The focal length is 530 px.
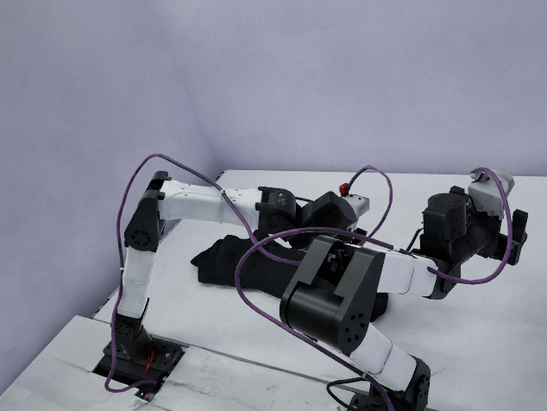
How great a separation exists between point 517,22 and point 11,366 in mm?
1397

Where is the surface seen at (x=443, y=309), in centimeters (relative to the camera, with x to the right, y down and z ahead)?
(34.5, 21.0, 107.7)

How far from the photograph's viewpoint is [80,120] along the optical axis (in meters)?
1.386

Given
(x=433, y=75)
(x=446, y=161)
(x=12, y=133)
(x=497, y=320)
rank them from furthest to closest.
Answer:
(x=446, y=161) → (x=433, y=75) → (x=12, y=133) → (x=497, y=320)

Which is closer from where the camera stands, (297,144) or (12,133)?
(12,133)

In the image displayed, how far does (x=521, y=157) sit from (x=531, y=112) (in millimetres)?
128

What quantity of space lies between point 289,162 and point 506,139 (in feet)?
2.146

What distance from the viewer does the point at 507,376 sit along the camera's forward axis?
0.920m

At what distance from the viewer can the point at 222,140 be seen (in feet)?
5.878

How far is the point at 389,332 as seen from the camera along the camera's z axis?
1068mm

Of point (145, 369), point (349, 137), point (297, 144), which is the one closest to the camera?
point (145, 369)

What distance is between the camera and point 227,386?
1.062 meters

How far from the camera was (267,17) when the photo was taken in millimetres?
1423

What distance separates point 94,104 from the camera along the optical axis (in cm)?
142.2

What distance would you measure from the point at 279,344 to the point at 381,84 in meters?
0.720

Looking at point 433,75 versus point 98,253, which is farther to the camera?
point 98,253

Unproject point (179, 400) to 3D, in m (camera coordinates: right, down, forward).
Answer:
(-0.192, 0.394, 1.068)

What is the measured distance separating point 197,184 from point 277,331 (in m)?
0.780

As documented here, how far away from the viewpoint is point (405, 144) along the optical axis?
1.470m

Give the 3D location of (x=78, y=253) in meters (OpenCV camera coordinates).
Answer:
(-0.520, 0.128, 1.399)

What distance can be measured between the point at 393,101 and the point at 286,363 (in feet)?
2.430

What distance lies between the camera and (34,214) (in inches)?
50.52
